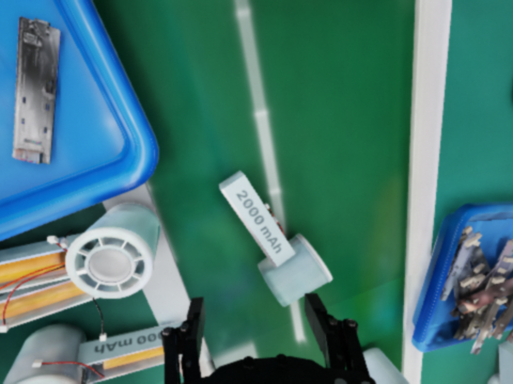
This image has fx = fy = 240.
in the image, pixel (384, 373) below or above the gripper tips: Below.
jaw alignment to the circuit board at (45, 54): Left: 140 millimetres, then up: 169 millimetres.
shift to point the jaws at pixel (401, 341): Right: 275 millimetres, then down: 229 millimetres.
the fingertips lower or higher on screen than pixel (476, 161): Lower.
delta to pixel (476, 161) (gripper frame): Right: 310 millimetres, then up: 82 millimetres, then forward: 163 millimetres.
